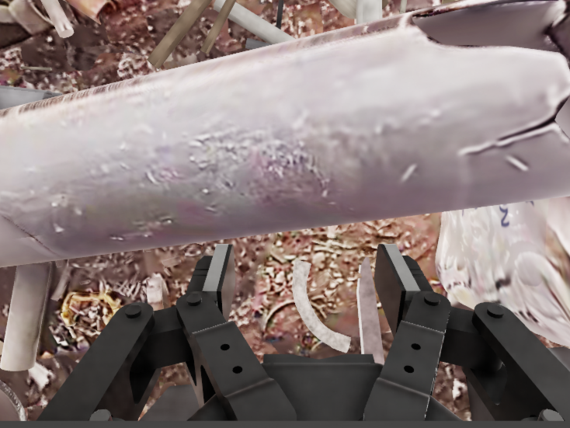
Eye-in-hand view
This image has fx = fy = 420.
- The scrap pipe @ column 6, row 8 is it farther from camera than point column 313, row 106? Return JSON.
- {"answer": true}
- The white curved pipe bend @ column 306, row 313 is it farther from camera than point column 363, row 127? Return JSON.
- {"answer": true}
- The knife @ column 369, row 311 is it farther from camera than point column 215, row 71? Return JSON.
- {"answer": true}
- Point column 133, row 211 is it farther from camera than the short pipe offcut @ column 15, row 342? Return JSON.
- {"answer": false}
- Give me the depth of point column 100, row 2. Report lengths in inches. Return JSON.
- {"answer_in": 22.6}
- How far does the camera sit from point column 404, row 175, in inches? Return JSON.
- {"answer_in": 8.3}
